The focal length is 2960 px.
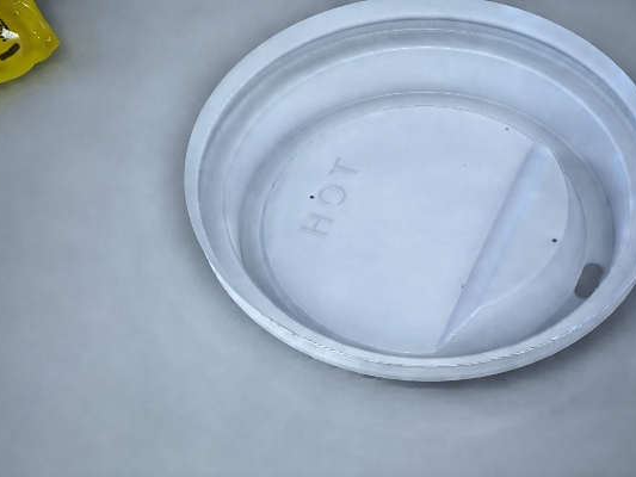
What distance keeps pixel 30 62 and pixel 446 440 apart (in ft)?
0.408

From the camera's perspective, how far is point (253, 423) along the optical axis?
55.6cm

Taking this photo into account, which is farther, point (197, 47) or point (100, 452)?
point (197, 47)

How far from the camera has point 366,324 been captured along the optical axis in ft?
1.860

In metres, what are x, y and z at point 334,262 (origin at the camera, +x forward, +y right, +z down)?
(0.577, 0.003, 0.005)

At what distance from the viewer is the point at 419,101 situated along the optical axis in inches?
23.80

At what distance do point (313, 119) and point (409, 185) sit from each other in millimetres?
27

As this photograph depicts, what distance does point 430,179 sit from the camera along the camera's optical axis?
58.9 centimetres

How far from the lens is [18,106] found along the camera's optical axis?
60.7cm

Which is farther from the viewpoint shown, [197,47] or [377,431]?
[197,47]

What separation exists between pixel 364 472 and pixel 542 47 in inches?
4.01

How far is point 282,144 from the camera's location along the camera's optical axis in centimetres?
59.8

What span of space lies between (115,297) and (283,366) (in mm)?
37

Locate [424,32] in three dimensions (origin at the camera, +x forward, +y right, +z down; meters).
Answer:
(0.602, 0.022, -0.042)

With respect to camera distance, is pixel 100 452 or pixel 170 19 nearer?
pixel 100 452

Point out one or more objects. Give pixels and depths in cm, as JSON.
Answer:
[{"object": "white lid", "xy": [382, 181], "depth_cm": 58.9}]

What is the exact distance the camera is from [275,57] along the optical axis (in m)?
0.593

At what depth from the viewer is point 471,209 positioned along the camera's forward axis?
584 millimetres
